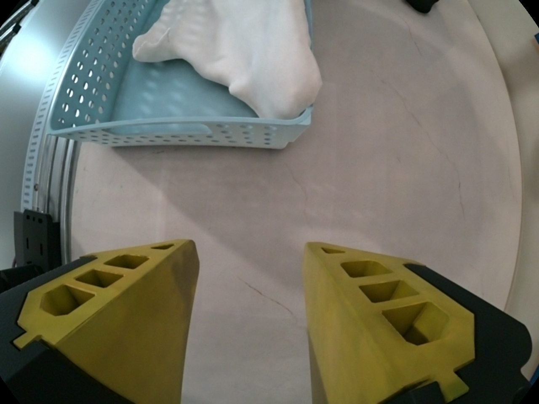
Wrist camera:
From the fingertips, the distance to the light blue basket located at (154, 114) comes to 7.6 inches.
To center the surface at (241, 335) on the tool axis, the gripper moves 0.8 inches left and 6.3 inches down.
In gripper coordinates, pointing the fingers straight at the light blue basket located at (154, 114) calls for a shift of 4.4 inches left and 1.7 inches up.
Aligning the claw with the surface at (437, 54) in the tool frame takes 10.5 inches right and 6.2 inches up.
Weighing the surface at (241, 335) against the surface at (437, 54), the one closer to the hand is the surface at (241, 335).
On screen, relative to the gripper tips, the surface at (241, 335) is lower.
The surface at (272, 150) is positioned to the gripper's right.
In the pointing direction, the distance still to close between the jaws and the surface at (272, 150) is 5.4 inches.
